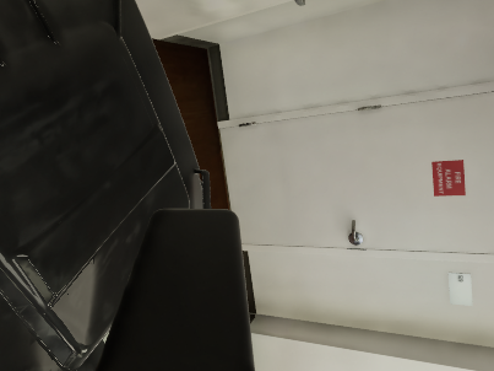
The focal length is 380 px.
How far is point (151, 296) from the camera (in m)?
0.140
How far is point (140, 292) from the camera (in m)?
0.142
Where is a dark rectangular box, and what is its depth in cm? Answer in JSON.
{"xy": [166, 334], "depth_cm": 12.2}
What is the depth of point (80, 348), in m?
0.361
